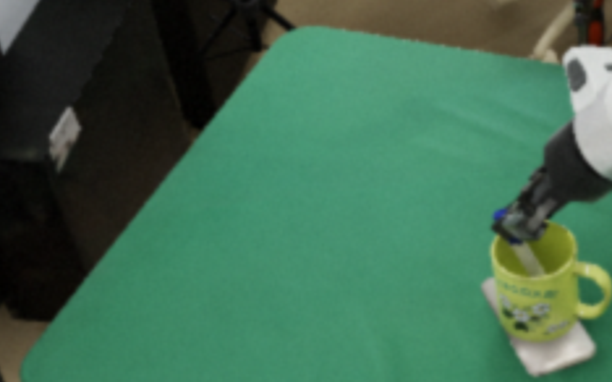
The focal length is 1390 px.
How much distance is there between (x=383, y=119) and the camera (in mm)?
1754

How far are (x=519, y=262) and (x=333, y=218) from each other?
0.262 m

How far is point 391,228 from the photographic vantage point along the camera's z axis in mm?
1599

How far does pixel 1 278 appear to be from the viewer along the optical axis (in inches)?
101.29

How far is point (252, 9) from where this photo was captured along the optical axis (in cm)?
260.7

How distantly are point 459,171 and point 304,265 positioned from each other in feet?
0.741

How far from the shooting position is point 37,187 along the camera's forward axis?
93.55 inches

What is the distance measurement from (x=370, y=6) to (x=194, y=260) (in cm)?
175.0

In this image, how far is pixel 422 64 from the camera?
1827 millimetres

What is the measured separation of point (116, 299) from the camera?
62.54 inches

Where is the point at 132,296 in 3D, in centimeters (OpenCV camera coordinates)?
(-19.8, 12.1, 158.8)

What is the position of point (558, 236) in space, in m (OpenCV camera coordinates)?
(0.258, 0.047, 1.417)

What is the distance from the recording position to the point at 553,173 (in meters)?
1.269

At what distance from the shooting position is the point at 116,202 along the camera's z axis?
8.588 ft

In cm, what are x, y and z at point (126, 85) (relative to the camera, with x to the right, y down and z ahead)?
(-33.6, -19.8, 264.4)
